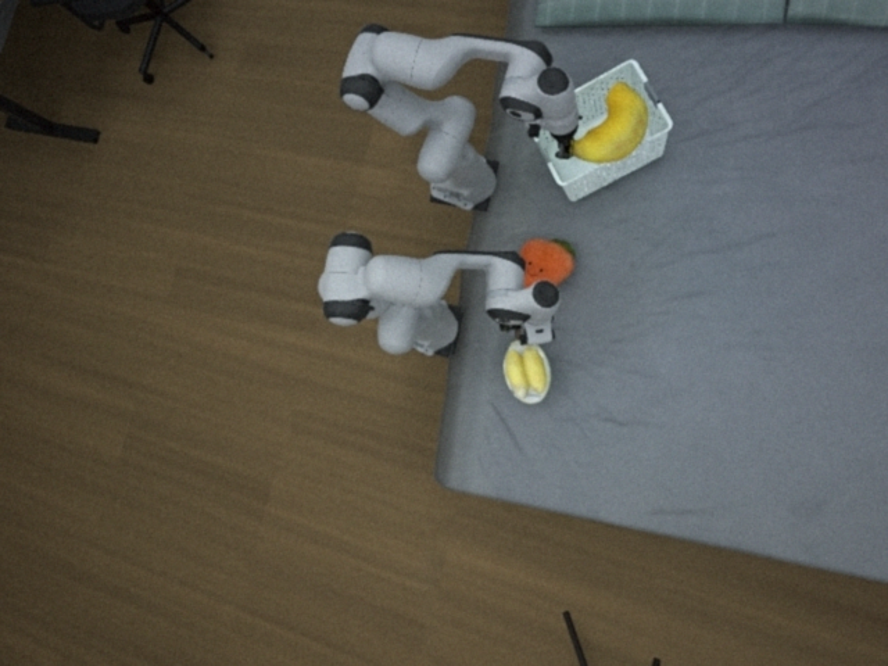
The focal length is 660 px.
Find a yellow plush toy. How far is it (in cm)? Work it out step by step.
Location: (633, 113)
Edges: (591, 162), (640, 95)
Size in the image = √((640 - 591)² + (162 - 95)²) = 83 px
Physical size ≈ 20.9 cm
Distance = focal length · physical size / size in the image = 660 · 20.9 / 83 = 166.2 cm
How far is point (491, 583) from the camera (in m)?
2.535
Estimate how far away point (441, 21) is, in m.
2.996
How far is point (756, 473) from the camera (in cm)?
185.8
